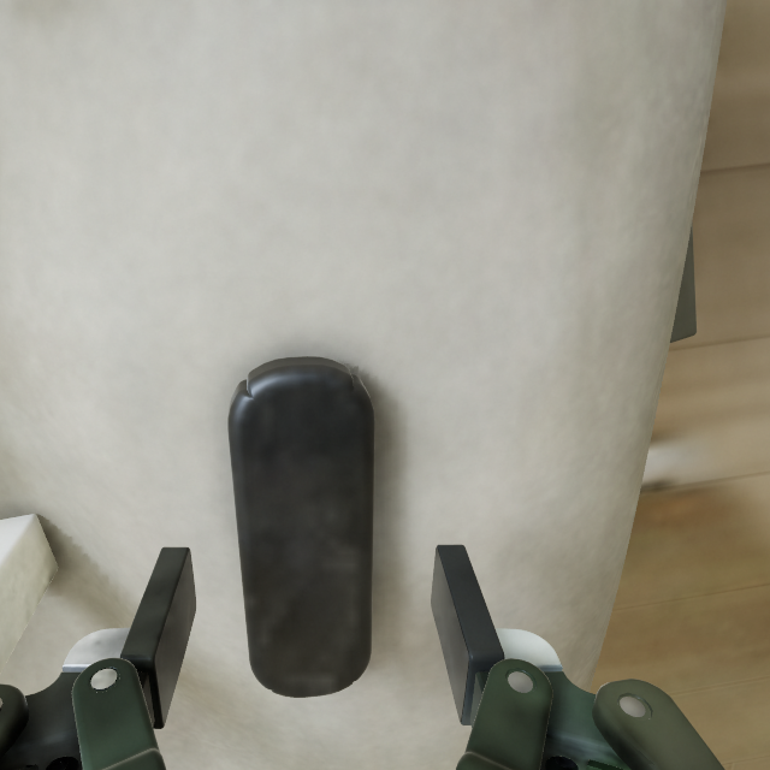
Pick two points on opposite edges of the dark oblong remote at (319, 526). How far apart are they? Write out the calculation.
Actual span ≈ 3.8 cm
Endpoints: (237, 526), (373, 526)
Span in pixels = 373 - 237 = 136 px
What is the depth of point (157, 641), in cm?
12.5
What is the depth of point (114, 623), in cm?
26.7
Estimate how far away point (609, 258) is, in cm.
17.4
